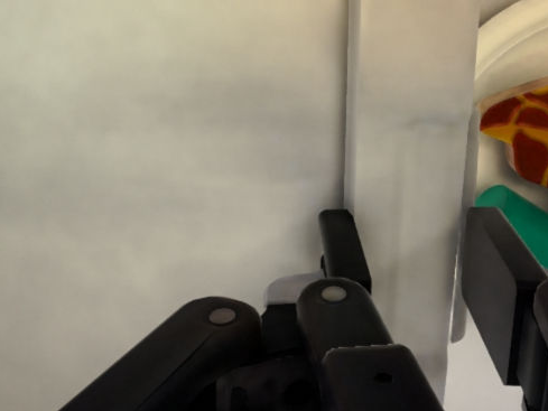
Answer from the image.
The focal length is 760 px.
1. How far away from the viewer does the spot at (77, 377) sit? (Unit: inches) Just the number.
7.2
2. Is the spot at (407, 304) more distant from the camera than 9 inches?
no
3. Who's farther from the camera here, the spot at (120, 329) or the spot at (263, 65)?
spot at (120, 329)
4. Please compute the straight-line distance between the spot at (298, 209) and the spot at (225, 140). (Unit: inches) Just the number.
0.9
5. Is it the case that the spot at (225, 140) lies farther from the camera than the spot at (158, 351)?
yes
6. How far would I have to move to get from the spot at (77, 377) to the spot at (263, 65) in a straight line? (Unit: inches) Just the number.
3.5
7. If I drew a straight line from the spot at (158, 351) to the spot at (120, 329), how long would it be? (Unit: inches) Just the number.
2.8
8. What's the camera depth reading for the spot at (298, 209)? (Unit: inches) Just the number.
6.6
